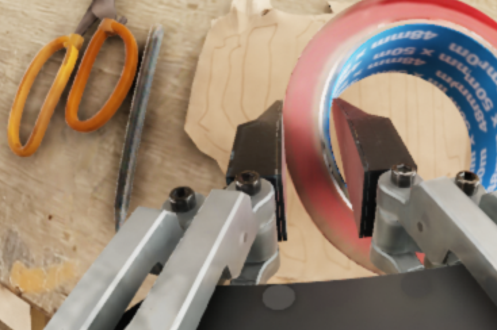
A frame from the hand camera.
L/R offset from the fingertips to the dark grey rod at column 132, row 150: 9.4 centimetres to the left
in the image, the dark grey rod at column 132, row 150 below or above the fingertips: below
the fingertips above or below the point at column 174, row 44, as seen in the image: below
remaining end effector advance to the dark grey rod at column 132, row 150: 4.4 centimetres
